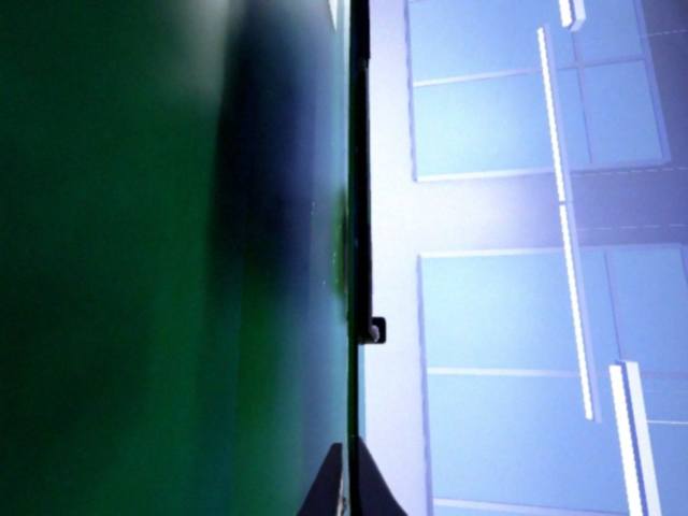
Does the spot at pixel (81, 254) or the spot at pixel (162, 26) sit farther from the camera? Tell me briefly.
=> It's the spot at pixel (162, 26).
For this image, determine the depth of the spot at pixel (68, 313). Roughly is fine. Tell me briefly.
=> 10 cm, roughly.
The spot at pixel (162, 26) from the spot at pixel (201, 266), distance? Roughly is fine. Tell me briefly.
=> 11 cm or so.
